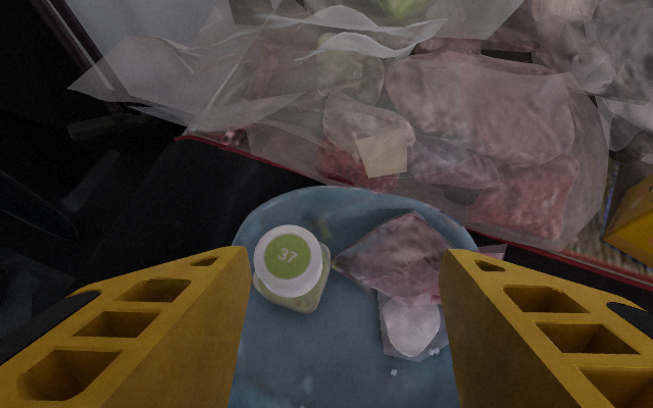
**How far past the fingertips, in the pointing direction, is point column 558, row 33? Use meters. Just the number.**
0.168

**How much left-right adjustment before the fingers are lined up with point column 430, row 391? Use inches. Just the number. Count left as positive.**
-1.8

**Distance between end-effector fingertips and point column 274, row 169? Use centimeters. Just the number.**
15.6

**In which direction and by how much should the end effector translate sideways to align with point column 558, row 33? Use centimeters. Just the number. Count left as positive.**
-12.6

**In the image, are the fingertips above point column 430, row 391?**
yes

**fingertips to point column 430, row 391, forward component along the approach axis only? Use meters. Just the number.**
0.021

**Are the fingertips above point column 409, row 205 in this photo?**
no

